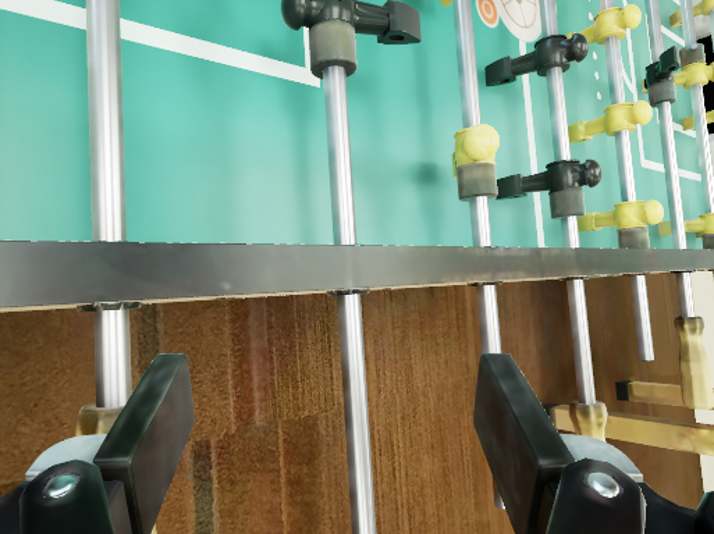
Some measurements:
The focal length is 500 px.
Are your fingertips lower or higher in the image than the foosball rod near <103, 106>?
lower

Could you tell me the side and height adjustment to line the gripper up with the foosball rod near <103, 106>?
left 11.2 cm, up 5.5 cm

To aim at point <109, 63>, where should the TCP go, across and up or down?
left 11.0 cm, up 7.4 cm

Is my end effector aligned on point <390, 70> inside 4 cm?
no

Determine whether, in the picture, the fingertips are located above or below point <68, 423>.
above

